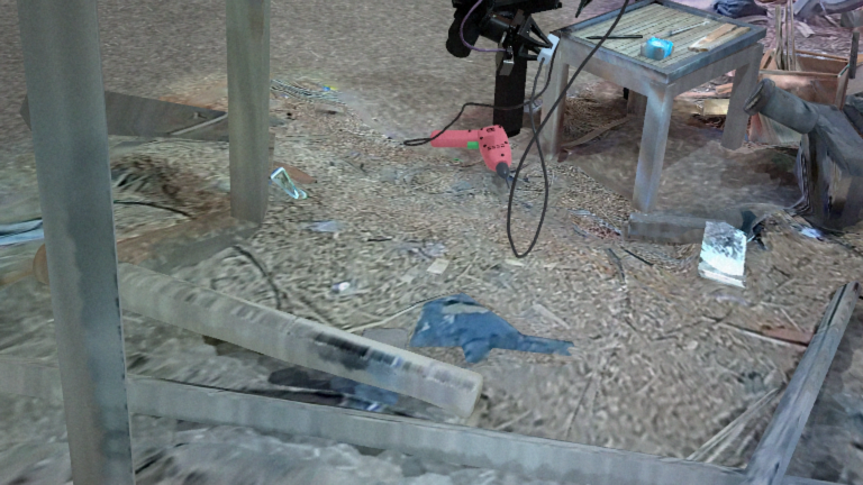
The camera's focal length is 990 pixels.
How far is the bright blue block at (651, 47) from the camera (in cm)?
225.8
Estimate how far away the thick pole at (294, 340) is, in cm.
172.2
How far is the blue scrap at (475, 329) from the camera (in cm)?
191.1
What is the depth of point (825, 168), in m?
2.182
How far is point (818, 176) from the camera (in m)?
2.217
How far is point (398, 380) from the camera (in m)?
1.673
